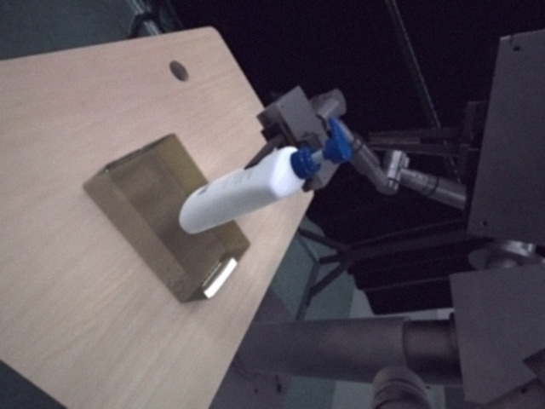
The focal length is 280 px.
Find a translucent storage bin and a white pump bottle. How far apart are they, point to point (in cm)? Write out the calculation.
Translucent storage bin: pixel (166, 169), depth ≈ 45.9 cm
White pump bottle: pixel (249, 191), depth ≈ 34.4 cm
Offset across the image ≈ 15.1 cm
Depth offset = 45.9 − 34.4 = 11.5 cm
Distance = √(offset across the image² + depth offset²) = √(15.1² + 11.5²) = 19.0 cm
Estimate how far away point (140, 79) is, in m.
0.56
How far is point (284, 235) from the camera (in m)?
0.79
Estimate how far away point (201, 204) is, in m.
0.40
